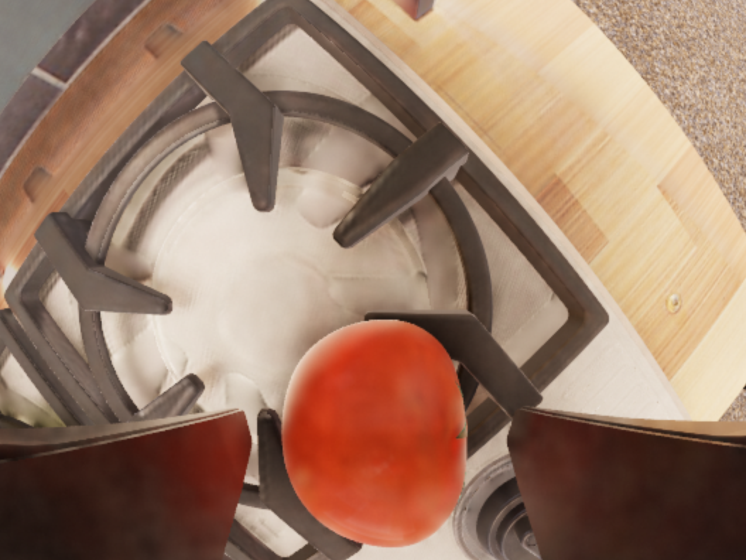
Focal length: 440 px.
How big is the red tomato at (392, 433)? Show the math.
Physical size ≈ 4.0 cm
Endpoints: (281, 433), (467, 433)
Apparent size = 467 − 281 = 186 px
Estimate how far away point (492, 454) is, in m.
0.126
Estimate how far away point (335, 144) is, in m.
0.119
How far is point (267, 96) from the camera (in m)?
0.104
